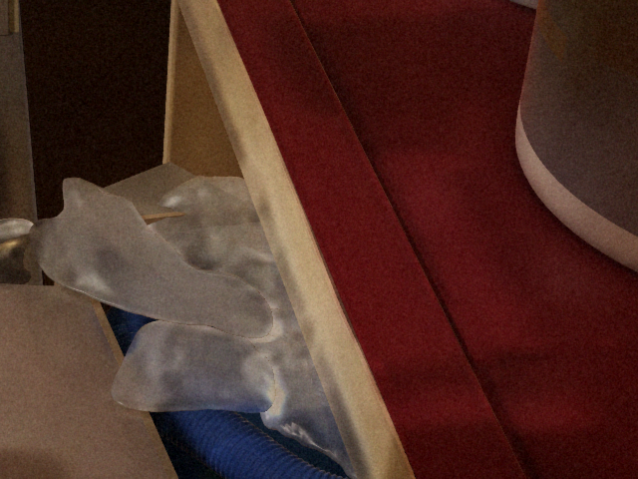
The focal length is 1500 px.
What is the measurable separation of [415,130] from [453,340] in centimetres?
20.4

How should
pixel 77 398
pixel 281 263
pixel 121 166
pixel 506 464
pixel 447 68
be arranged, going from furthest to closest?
pixel 121 166 > pixel 447 68 > pixel 281 263 > pixel 77 398 > pixel 506 464

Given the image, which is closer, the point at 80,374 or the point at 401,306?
the point at 401,306

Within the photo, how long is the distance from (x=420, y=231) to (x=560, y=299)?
0.290 feet

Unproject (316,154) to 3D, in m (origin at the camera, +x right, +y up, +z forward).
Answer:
(-0.001, 0.049, 0.864)

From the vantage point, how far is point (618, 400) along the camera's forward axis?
0.739 meters

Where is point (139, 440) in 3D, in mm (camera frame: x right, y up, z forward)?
(-93, -103, 775)

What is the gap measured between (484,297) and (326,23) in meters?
0.289

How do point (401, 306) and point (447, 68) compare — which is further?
point (447, 68)

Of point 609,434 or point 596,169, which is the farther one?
point 596,169

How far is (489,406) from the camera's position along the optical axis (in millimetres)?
712

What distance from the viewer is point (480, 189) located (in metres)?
0.871

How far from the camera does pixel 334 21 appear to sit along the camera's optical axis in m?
1.009

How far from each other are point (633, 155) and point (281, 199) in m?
0.202

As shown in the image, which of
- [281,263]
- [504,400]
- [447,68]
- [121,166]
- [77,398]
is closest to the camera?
[504,400]

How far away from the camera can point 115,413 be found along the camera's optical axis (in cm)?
79.2

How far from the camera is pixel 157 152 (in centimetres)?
214.9

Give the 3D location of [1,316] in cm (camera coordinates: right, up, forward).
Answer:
(-18.1, -4.4, 86.1)

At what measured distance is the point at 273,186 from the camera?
0.878 metres

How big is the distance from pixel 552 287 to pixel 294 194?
151 mm

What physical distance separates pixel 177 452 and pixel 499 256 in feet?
0.699

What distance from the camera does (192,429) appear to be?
81.7 centimetres

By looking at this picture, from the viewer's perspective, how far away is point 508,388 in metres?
0.737
